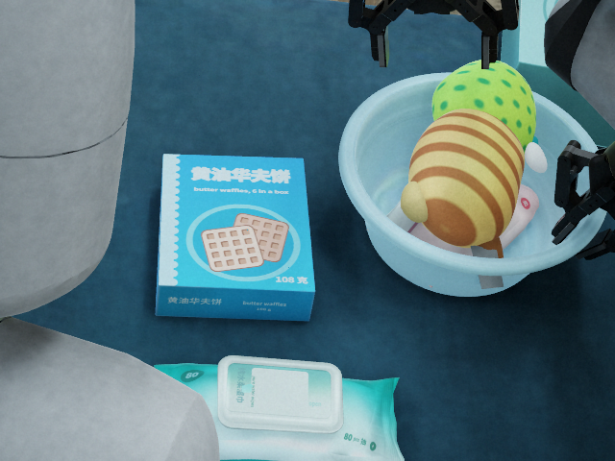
Along the viewing direction, how far away is the blue waffle box at (231, 255)?
(A) 2.34 m
(B) 1.15 m
(B) 1.15 m
Along the viewing direction, how far away is pixel (66, 261)?
(A) 0.32 m
(B) 0.57 m
(B) 0.57 m
Along the viewing direction, how far away is pixel (405, 325)?
(A) 1.18 m
(B) 2.16 m
(A) 1.18 m
